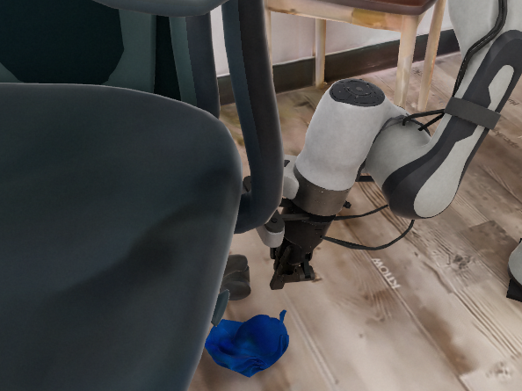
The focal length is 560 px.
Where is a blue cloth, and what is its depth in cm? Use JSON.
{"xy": [269, 338], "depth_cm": 92.7}
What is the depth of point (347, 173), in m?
0.747
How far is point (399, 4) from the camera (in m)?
1.016
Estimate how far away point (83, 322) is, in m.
0.424
